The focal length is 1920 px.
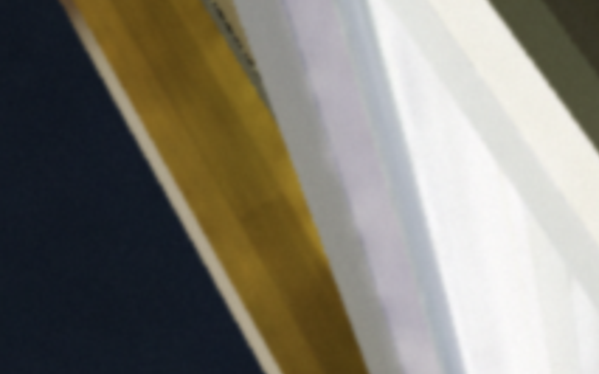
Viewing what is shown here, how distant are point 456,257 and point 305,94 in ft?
0.322

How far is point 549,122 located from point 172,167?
174.9 centimetres

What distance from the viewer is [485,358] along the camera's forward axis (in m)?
0.790

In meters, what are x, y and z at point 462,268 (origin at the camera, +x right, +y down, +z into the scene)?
(0.061, 0.030, 0.716)

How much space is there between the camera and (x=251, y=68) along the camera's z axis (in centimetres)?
214.1

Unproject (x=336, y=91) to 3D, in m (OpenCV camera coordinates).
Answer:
(0.012, -0.032, 0.634)

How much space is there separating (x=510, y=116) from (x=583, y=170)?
0.023 metres

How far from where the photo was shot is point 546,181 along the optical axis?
45.5 centimetres

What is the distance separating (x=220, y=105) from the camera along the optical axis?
2.222 metres

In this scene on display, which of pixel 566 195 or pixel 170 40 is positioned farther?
pixel 170 40

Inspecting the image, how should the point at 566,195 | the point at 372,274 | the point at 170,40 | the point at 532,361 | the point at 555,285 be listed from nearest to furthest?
the point at 566,195, the point at 555,285, the point at 372,274, the point at 532,361, the point at 170,40

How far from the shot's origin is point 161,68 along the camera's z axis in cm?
226.1

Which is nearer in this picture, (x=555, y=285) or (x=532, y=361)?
(x=555, y=285)

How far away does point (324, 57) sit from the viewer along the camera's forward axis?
2.019ft

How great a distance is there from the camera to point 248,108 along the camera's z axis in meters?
2.214

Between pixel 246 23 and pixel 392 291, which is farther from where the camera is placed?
pixel 392 291

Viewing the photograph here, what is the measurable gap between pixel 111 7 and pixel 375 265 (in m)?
1.614

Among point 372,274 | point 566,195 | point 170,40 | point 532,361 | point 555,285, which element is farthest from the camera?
point 170,40

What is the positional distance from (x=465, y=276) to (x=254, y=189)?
4.735 ft

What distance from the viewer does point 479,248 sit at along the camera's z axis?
0.710 meters

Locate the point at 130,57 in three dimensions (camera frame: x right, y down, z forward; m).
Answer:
(-0.200, -0.153, 2.276)

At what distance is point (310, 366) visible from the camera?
204.6 centimetres

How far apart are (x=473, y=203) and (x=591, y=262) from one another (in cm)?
22.6
